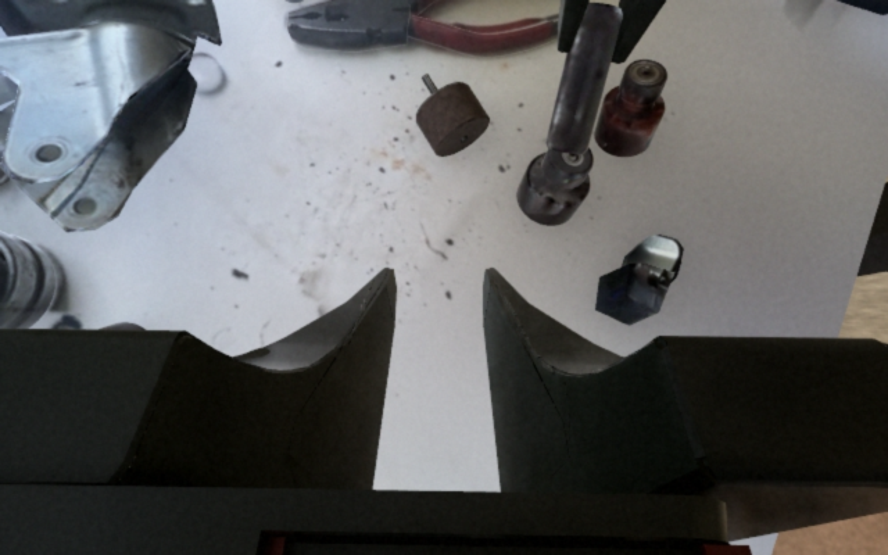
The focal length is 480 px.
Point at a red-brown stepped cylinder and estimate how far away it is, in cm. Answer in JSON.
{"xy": [627, 132], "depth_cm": 27.1}
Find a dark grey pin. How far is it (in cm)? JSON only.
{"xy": [591, 54], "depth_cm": 12.5}
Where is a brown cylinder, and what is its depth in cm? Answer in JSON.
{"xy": [444, 107], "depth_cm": 26.0}
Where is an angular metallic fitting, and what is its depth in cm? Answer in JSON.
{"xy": [630, 292], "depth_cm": 25.2}
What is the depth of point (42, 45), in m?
0.206
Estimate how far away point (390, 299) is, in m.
0.138
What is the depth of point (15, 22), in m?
0.220
